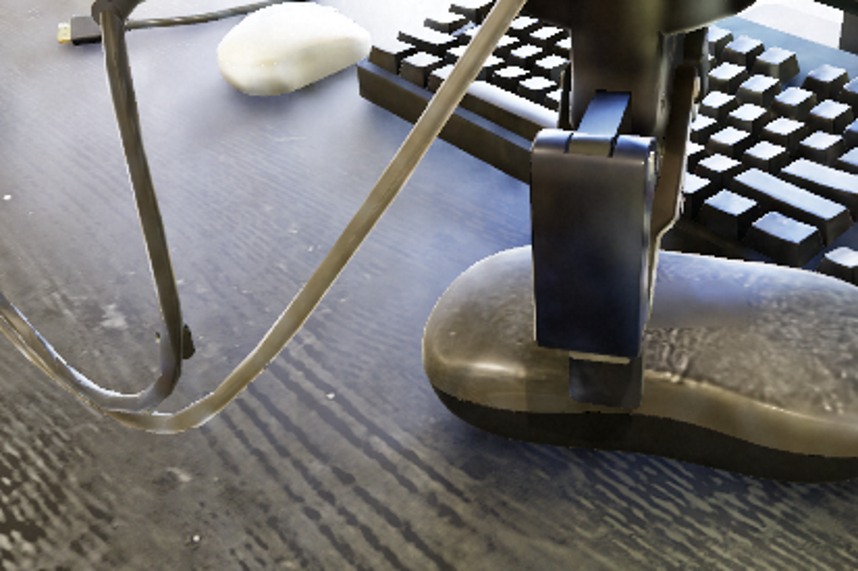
How wide is the white computer mouse @ (298, 50) from the gripper's point of view (cm)?
Answer: 4.9 cm
depth from camera for the white computer mouse @ (298, 50)
Measure in cm.
Answer: 59.3 cm
The length of the white computer mouse @ (298, 50) is what (cm)?
Answer: 8.6 cm
